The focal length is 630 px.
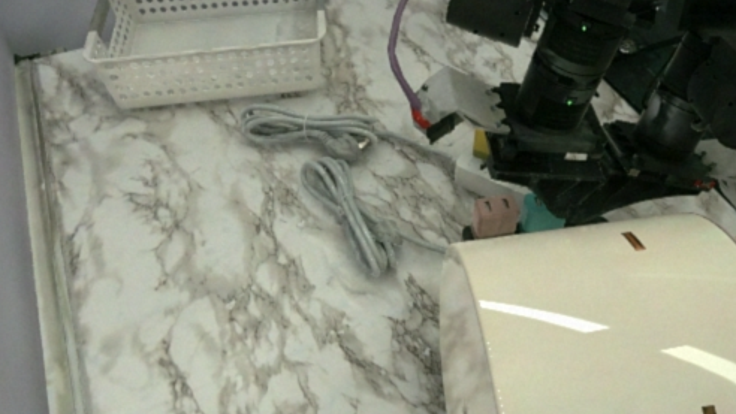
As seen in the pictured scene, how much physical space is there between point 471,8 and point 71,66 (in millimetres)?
674

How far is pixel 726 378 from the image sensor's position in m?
0.313

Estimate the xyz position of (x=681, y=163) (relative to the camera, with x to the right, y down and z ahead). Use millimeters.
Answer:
(283, -39, 555)

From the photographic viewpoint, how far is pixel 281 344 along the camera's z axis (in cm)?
61.7

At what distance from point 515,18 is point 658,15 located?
590mm

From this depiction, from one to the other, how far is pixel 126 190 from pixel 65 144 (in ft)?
0.409

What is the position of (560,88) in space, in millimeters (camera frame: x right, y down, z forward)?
(146, -89, 473)

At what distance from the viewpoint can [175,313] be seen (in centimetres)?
64.6

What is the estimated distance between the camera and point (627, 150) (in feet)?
1.845

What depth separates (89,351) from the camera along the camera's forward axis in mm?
623

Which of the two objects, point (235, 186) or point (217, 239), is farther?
point (235, 186)

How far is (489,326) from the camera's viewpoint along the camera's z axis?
0.339m

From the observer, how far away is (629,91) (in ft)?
2.732

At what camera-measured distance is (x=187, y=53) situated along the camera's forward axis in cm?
78.4

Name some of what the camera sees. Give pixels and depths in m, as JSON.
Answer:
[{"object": "white plastic basket", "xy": [202, 59], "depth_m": 0.799}]

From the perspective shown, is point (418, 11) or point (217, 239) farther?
point (418, 11)

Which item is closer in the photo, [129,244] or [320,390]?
[320,390]

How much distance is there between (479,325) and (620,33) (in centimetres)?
24.1
